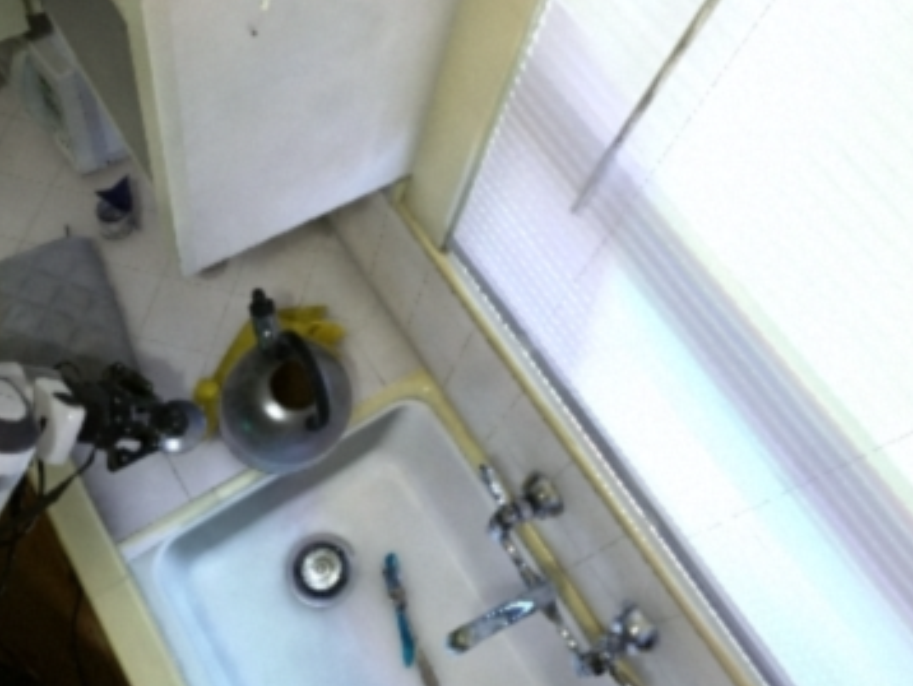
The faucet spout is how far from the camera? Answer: ~1.048 metres.
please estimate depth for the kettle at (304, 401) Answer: ~1.321 metres.
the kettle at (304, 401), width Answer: ~0.183 metres.
